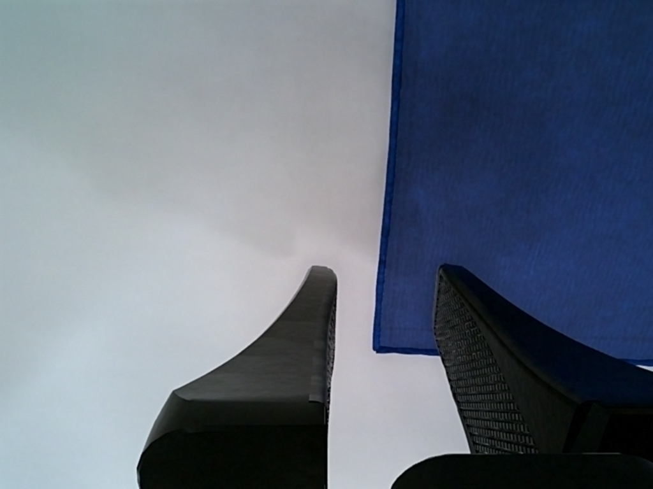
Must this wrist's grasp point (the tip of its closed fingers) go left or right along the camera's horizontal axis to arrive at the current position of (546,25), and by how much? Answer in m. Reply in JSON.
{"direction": "right", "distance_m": 0.035}

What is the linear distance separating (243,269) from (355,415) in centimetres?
7.0

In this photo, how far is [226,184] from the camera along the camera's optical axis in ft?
0.47

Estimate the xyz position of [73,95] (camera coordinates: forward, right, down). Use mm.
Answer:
(140, -74, -43)

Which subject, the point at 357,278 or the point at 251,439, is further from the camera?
the point at 357,278

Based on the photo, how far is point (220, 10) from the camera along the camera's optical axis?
123mm

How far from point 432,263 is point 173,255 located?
0.08 metres

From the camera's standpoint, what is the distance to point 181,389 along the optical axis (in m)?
0.07

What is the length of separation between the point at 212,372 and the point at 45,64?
0.11m

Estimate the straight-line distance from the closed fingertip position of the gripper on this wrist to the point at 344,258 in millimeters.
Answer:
23

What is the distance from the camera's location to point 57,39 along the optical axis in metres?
0.13

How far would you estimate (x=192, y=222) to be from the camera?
0.500 feet

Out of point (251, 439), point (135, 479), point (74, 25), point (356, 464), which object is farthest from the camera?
point (135, 479)

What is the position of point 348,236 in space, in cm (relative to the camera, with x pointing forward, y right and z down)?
(14.6, 0.7, -0.2)

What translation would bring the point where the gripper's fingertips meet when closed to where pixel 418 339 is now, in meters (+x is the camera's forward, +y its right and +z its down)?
(0.027, 0.014, 0.018)

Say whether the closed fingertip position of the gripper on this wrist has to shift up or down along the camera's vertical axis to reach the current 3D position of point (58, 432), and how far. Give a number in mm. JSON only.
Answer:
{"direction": "down", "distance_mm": 69}

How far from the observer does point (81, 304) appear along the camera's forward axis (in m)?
0.17

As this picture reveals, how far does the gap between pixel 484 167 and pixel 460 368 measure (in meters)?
0.05

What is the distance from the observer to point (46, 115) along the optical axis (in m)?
0.14

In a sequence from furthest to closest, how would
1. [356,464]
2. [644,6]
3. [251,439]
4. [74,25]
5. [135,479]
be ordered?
[135,479] > [356,464] > [74,25] > [644,6] > [251,439]

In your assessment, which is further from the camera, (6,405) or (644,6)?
(6,405)

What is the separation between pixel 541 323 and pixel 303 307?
0.05 meters

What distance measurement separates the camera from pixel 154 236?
0.515ft

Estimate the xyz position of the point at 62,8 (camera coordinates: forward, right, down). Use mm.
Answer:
(129, -71, -64)

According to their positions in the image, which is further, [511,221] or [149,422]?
[149,422]

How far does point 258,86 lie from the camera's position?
0.13m

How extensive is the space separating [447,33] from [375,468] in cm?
15.8
